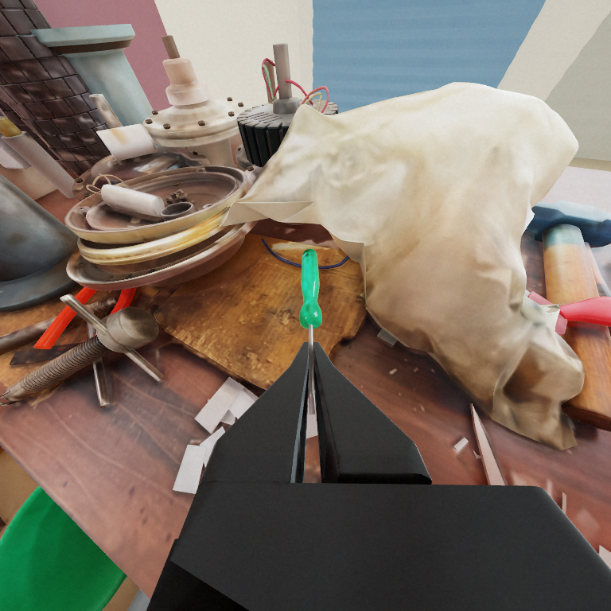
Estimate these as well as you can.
### Which sits closer to the camera, the white fan motor near (201, 127) or the gear puller near (114, 336), in this frame?
gear puller

### Can you see whether the green handled screwdriver near (313, 321) or the fan motor housing near (136, 261) is farther from the camera?
fan motor housing

### What's the camera depth reading for pixel (487, 219) in cm?
13.3

### So how far is the gear puller near (114, 336) from the fan motor housing near (136, 261) in cm?
6.2

